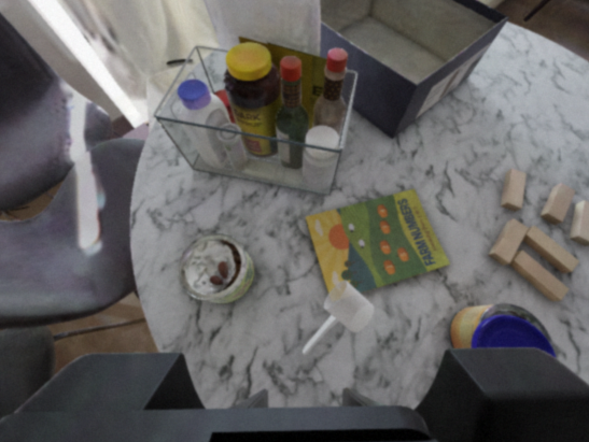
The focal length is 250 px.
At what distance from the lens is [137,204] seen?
0.419 metres

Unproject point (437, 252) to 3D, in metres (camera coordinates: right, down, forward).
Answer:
(0.220, 0.047, 0.373)

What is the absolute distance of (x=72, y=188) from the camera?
763 mm

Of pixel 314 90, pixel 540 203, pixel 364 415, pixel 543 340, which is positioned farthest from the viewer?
pixel 540 203

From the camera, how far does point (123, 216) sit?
75.6cm

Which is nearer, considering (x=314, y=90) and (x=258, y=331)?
(x=258, y=331)

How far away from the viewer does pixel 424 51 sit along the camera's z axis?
553 millimetres

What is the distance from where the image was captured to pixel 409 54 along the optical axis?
0.549m

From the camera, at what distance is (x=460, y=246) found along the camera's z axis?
0.382 metres

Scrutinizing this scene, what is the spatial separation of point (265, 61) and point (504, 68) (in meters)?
0.581

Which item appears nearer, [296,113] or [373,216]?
[296,113]

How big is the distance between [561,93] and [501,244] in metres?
0.430

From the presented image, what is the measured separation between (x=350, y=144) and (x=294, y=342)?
34.6 centimetres

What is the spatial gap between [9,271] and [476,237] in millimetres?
925

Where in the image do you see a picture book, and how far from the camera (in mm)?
(364, 258), 370 mm

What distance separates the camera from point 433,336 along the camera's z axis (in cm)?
33.7

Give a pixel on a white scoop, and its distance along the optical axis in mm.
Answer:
(362, 312), 306 mm

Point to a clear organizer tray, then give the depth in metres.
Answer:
(276,168), 0.375 metres

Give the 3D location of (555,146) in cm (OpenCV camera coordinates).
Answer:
(50.0, -14.3, 45.2)

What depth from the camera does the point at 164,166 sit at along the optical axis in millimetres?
447
